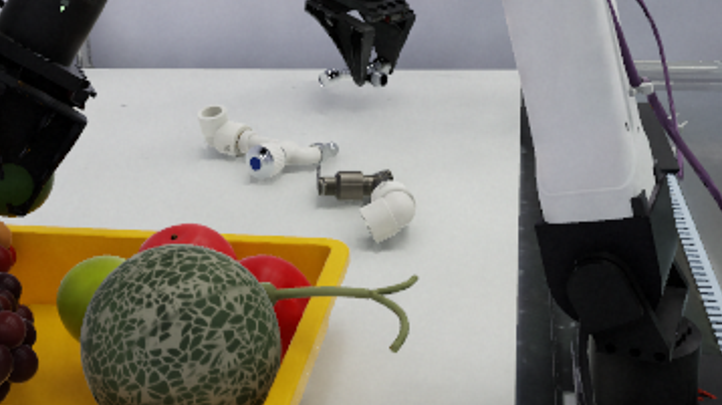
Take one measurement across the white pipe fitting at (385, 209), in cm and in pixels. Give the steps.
Actual span ≈ 4.9 cm
Edges: (365, 220), (413, 196)
Span in pixels = √((413 − 365)² + (220 − 196)²) = 54 px
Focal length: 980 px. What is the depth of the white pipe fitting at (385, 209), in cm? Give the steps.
Depth = focal length × actual span / span in pixels = 980 × 4.9 / 54 = 88.9 cm
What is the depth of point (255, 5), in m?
1.498
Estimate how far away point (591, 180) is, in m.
0.524
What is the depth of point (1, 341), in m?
0.546
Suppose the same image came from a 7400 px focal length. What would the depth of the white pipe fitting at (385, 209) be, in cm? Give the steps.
Depth = focal length × actual span / span in pixels = 7400 × 4.9 / 54 = 671.5 cm
